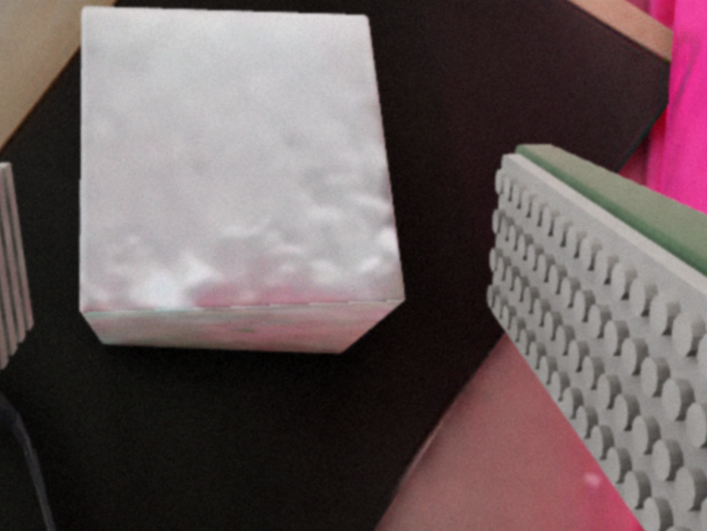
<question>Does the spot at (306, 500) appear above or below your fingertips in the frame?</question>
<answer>below</answer>
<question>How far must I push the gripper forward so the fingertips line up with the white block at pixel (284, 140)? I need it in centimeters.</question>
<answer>about 2.5 centimeters</answer>
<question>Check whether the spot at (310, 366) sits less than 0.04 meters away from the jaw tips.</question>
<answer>no</answer>
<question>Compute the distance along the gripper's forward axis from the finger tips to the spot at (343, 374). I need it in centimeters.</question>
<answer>about 5.0 centimeters</answer>
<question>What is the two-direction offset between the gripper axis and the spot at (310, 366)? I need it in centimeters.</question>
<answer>right 0.9 centimeters; down 4.3 centimeters</answer>
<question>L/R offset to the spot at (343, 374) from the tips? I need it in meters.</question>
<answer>right 0.016 meters</answer>
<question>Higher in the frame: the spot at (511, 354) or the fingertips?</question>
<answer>the fingertips</answer>
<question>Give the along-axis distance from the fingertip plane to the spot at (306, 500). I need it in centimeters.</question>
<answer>about 3.8 centimeters</answer>
